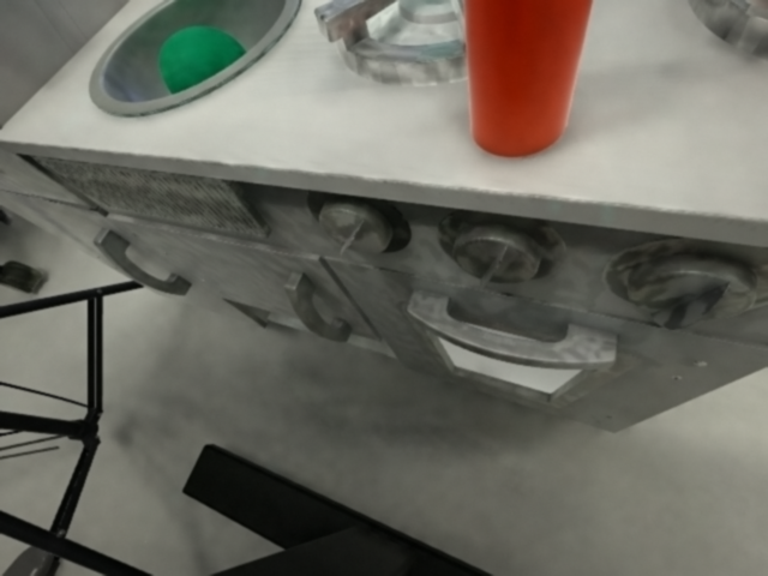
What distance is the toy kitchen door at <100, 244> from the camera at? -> 15.0 inches.
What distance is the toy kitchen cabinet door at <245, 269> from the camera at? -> 13.5 inches.
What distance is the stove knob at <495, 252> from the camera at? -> 6.5 inches.
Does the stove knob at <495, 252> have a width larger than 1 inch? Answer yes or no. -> Yes.
